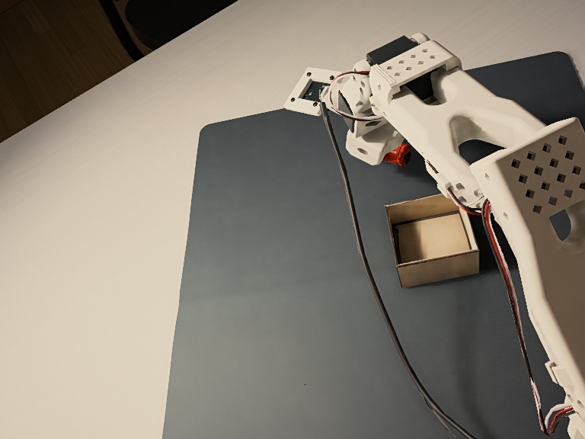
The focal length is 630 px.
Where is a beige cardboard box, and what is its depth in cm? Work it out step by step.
Location: (433, 242)
Edge pixels: (425, 195), (442, 280)
Size in pixels = sqrt((442 - 425)^2 + (280 - 195)^2) = 87 px
True size: about 7.3 cm
Depth = focal length * true size / size in pixels = 630 * 7.3 / 87 = 52.9 cm
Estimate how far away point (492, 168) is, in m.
0.291
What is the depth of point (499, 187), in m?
0.292
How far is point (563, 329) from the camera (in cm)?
29.3
